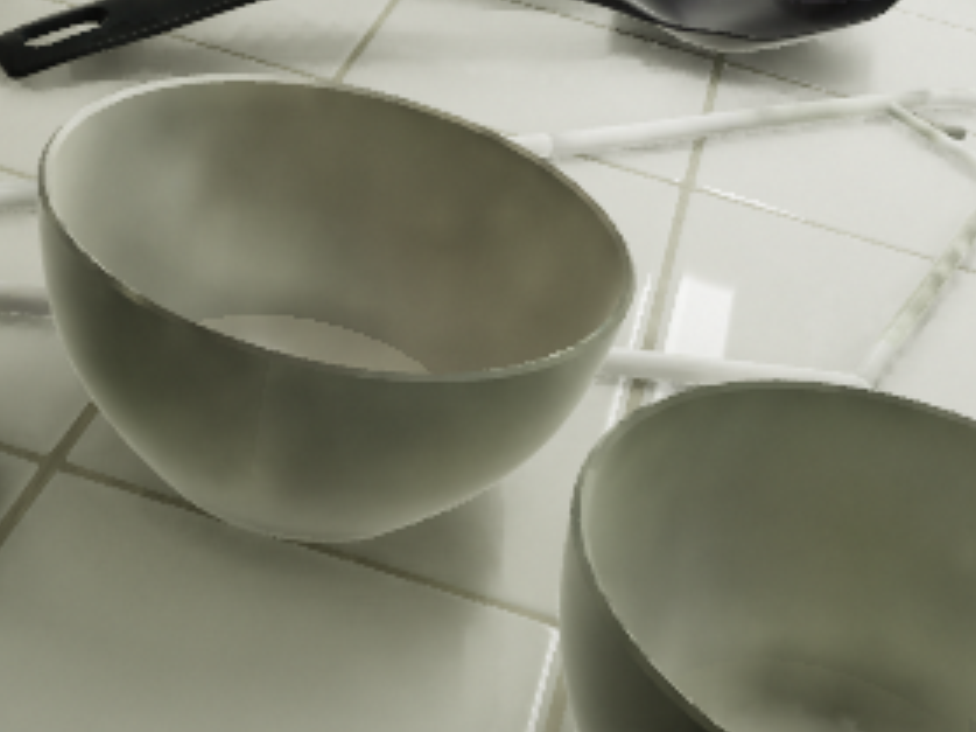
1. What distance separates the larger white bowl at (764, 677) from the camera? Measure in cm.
Maybe 35.7 cm.
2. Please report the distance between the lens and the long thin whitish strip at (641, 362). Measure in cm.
I'd say 45.2 cm.
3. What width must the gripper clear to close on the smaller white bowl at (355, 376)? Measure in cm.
roughly 11.5 cm
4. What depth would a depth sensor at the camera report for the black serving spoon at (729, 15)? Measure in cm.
Looks like 67.1 cm.
